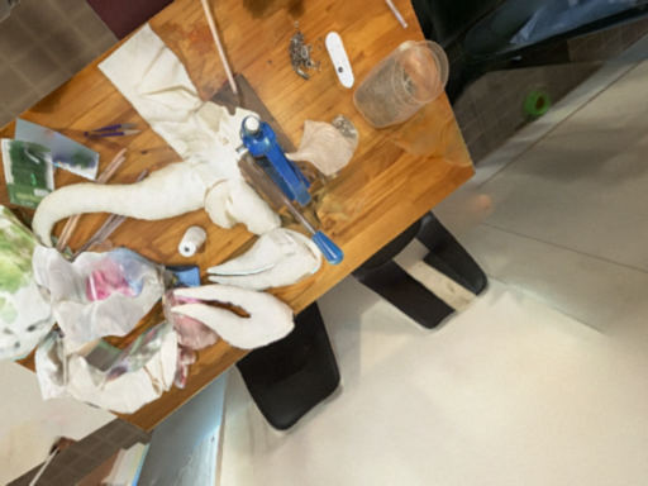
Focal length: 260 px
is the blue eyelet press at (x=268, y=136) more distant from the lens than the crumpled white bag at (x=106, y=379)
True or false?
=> false
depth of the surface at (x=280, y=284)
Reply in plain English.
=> About 751 mm.
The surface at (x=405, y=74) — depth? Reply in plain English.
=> The surface at (x=405, y=74) sits about 643 mm away.
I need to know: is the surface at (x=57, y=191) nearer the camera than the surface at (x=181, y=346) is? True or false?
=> true
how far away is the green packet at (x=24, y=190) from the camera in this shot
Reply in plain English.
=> 561 mm.
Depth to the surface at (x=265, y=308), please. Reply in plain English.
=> 739 mm from the camera.
